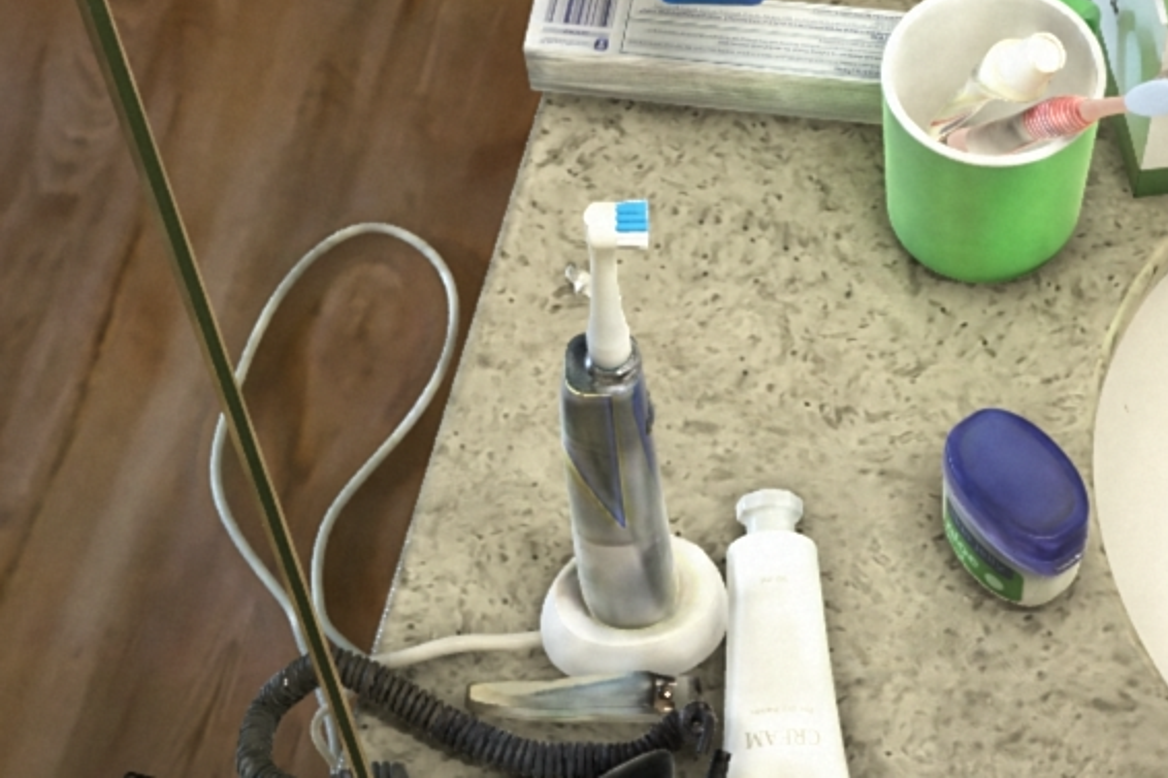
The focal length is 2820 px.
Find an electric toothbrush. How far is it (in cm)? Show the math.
Pixel: (605, 469)
Edge pixels: (567, 486), (659, 474)
Span in pixels = √((659 − 567)² + (486 − 474)²) = 93 px
Physical span ≈ 2.8 cm
Distance from the camera = focal length × physical span / span in pixels = 2820 × 2.8 / 93 = 84.9 cm
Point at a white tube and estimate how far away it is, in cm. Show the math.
Pixel: (772, 580)
Edge pixels: (726, 654), (829, 654)
Span in pixels = 829 − 726 = 103 px
Physical span ≈ 3.3 cm
Distance from the camera = focal length × physical span / span in pixels = 2820 × 3.3 / 103 = 90.3 cm
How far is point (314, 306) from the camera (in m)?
2.029
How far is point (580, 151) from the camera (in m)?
1.060
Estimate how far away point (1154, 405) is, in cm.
105.9
